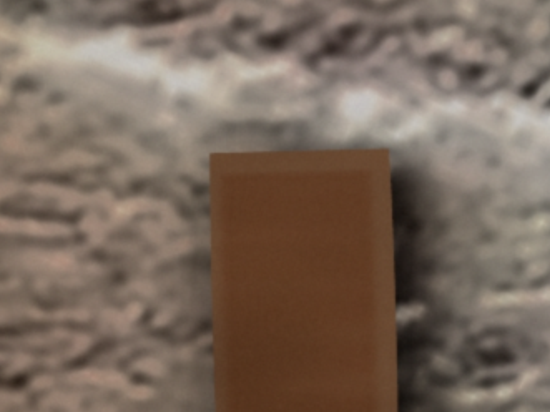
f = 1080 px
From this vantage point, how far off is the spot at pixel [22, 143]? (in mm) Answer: 134 millimeters
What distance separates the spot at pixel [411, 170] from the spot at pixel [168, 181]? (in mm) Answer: 30 millimeters
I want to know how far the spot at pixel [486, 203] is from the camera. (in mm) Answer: 134 millimeters
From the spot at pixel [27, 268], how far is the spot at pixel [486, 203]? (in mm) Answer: 58 millimeters
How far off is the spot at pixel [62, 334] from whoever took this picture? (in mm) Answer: 137 millimeters
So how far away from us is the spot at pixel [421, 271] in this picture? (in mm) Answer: 135 millimeters
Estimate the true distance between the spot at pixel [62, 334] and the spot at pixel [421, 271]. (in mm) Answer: 46 millimeters
